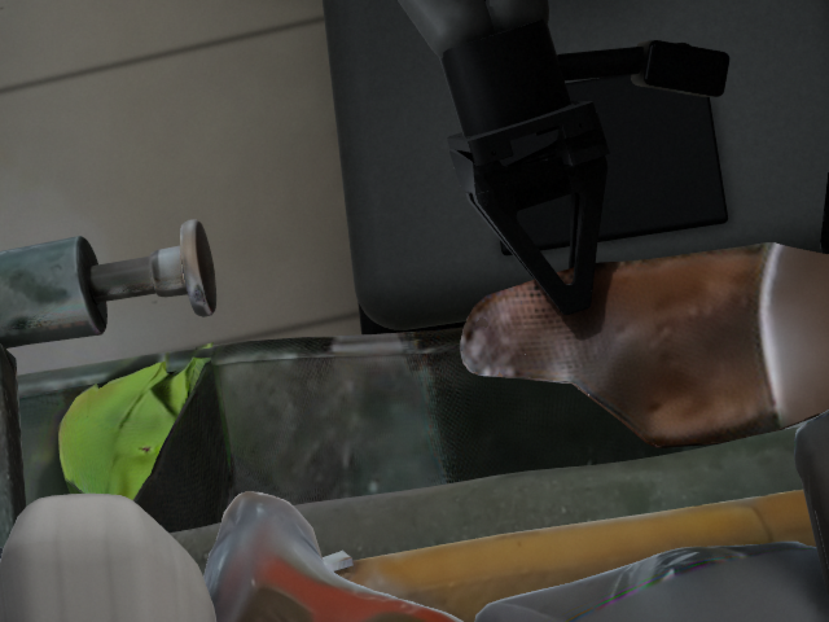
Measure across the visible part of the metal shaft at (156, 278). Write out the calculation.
True span ≈ 6.2 cm
Endpoints: (90, 295), (213, 264)
Span in pixels = √((213 - 90)² + (295 - 264)²) = 127 px
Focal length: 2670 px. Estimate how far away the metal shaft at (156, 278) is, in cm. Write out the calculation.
Depth = focal length · true span / span in pixels = 2670 · 6.2 / 127 = 130.3 cm
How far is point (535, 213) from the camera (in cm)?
234.0
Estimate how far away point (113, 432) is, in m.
1.74
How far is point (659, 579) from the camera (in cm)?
111.2
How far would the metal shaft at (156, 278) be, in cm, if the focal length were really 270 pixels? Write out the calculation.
Depth = focal length · true span / span in pixels = 270 · 6.2 / 127 = 13.2 cm
